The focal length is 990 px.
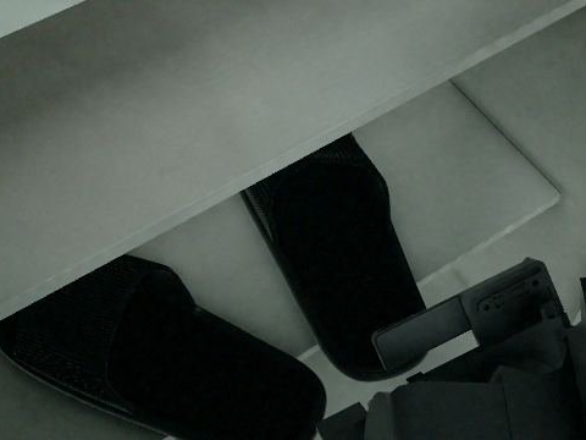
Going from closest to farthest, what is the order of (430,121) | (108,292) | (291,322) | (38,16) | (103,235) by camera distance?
(38,16) → (103,235) → (108,292) → (291,322) → (430,121)

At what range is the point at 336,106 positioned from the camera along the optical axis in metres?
0.504

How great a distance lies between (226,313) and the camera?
2.340ft

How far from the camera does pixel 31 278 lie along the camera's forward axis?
1.480ft

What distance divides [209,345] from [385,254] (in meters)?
0.145

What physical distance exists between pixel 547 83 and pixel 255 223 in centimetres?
23.7

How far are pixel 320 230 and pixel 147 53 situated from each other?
253 mm

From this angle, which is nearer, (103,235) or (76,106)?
(103,235)

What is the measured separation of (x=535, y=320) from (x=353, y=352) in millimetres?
188

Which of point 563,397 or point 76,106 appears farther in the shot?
point 76,106

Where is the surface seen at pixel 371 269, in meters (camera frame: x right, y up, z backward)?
(0.057, -0.036, -0.719)

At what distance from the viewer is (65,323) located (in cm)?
65.4

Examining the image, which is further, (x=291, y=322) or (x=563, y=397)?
(x=291, y=322)

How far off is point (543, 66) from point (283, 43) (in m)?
0.260

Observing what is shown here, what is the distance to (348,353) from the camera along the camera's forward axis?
0.678 metres

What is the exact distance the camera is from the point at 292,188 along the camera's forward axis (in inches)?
29.93

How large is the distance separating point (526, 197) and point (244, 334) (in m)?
0.249

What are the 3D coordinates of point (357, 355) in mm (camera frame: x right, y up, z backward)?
(44, -92, -678)

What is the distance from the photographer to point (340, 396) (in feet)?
3.052

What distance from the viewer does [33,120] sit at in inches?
19.72

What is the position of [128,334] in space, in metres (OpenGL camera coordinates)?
(-0.114, -0.079, -0.693)

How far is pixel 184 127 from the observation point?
19.58 inches

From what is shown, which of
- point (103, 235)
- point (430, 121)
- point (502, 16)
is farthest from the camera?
point (430, 121)
